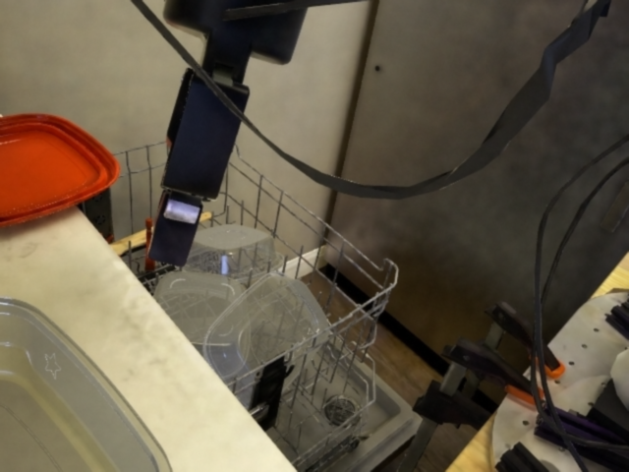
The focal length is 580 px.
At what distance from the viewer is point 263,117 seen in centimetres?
137.5

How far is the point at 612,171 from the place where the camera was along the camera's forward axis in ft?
1.640

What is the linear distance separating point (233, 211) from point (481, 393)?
829 millimetres

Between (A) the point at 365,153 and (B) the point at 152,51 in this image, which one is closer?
(B) the point at 152,51

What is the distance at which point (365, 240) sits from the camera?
1668 mm

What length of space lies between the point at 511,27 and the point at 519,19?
0.021 metres

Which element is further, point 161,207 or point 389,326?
point 389,326

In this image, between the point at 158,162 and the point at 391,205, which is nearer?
the point at 158,162

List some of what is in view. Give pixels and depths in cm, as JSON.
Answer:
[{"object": "dish rack", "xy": [274, 367], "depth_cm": 73.1}]

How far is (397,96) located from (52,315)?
111.6 centimetres

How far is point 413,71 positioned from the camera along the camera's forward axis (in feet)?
4.408

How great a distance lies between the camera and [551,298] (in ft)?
4.176

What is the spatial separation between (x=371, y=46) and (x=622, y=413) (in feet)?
3.504

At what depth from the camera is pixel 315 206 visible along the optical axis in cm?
173.5

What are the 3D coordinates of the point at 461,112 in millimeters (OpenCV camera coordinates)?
(328, -275, 1285)

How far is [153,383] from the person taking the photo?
0.409 metres

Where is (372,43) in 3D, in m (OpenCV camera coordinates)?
(0.143, -0.469, 1.404)

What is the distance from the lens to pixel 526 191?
4.039ft
